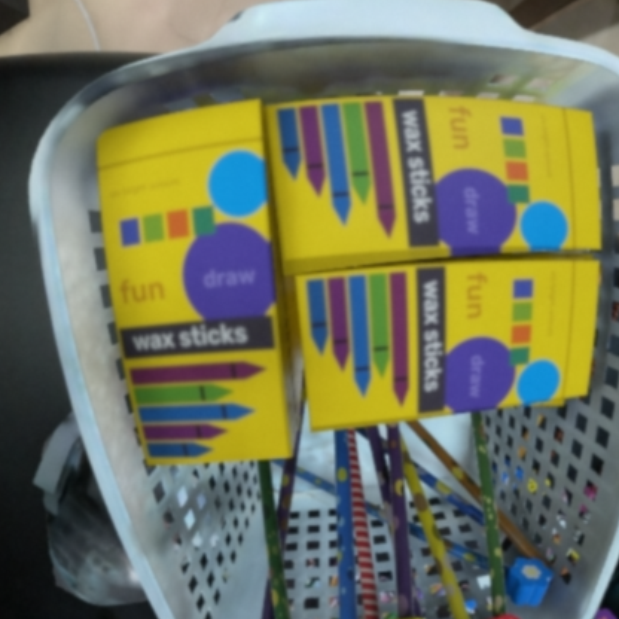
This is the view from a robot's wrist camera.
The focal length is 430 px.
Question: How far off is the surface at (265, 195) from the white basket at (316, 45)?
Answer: 4.3cm.

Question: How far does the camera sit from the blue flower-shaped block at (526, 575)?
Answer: 15.6cm.

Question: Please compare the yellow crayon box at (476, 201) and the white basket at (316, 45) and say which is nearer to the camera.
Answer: The white basket.

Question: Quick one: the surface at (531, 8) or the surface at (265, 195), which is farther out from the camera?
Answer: The surface at (531, 8).

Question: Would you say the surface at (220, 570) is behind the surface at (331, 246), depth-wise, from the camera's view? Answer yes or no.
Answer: Yes.

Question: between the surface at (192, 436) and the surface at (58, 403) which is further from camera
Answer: The surface at (58, 403).

